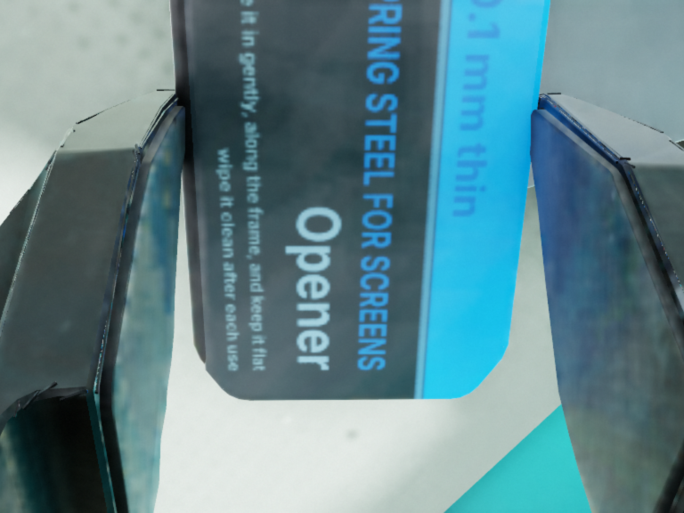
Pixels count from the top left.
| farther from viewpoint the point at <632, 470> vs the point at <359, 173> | point at <359, 173> |
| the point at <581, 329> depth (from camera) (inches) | 3.5 |
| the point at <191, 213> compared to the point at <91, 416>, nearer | point at <91, 416> |
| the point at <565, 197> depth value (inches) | 3.8 |
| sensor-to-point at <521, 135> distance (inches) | 4.3 |
